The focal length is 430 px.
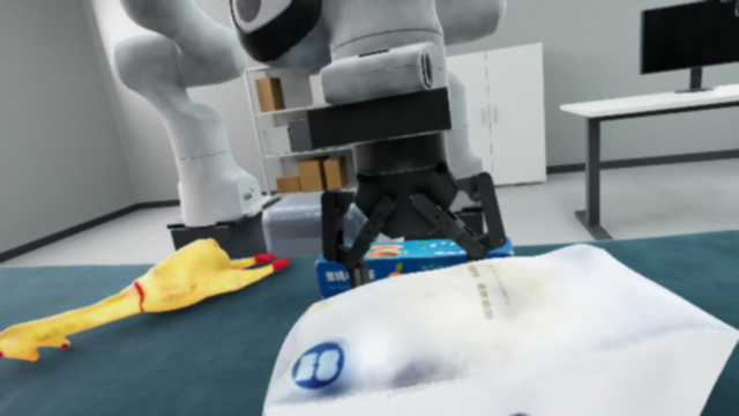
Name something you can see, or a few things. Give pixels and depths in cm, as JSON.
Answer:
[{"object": "yellow rubber chicken", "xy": [172, 290], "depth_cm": 49.4}]

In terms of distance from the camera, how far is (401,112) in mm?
263

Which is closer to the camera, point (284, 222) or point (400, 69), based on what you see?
point (400, 69)

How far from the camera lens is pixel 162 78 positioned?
820 millimetres

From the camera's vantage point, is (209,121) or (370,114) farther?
(209,121)

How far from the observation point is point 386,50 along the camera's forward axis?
0.274 meters

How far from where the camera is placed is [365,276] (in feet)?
1.191

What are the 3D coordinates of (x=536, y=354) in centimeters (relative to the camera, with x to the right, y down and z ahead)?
(7.2, 6.3, 18.5)

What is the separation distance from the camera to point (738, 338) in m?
0.185

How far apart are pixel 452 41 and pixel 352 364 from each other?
2.115ft

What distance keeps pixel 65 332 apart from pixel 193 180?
46.8 cm

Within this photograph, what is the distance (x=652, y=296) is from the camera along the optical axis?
0.206 m

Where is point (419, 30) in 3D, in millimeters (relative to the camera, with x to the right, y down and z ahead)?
(35, -123, 296)

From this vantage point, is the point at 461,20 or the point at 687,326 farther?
the point at 461,20

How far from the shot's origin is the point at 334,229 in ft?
1.158

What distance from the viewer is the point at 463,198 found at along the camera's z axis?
0.742 metres

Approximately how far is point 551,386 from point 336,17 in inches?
10.61

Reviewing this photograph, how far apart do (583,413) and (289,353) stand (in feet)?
0.452
